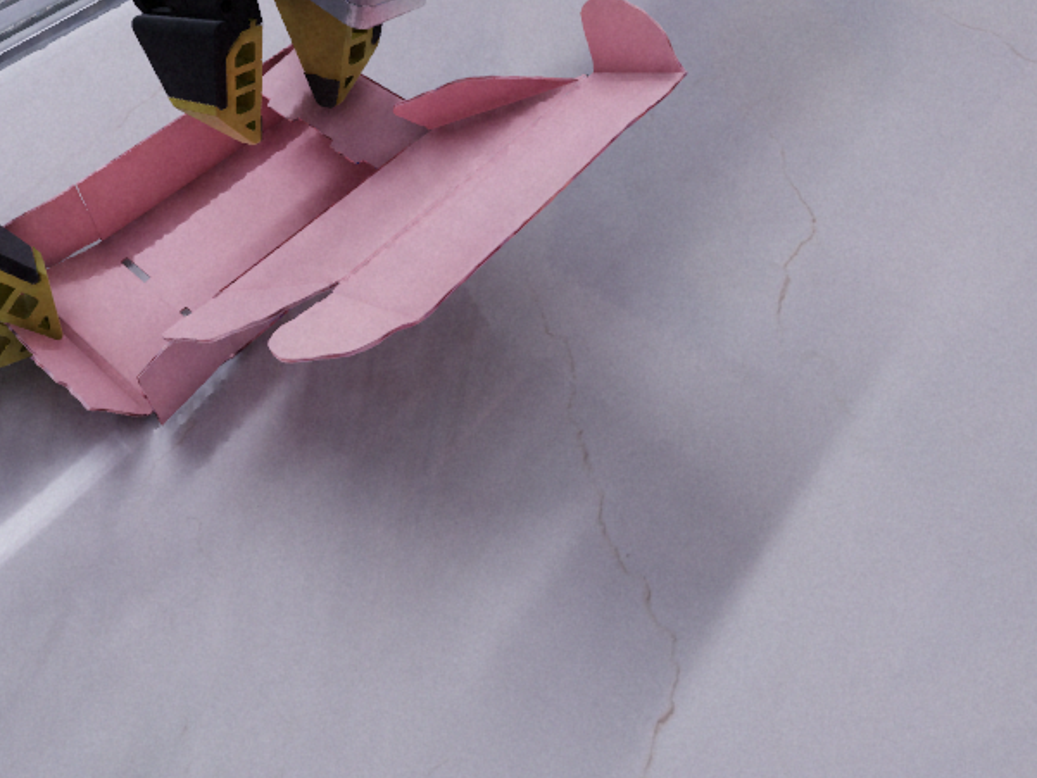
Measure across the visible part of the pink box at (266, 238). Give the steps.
True span: about 27.4 cm
Edge pixels: (50, 375), (636, 5)
Apparent span = sqrt((636 - 50)^2 + (375 - 5)^2) = 693 px
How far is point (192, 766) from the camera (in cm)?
28.1
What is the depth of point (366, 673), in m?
0.299
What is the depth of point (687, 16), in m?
0.545
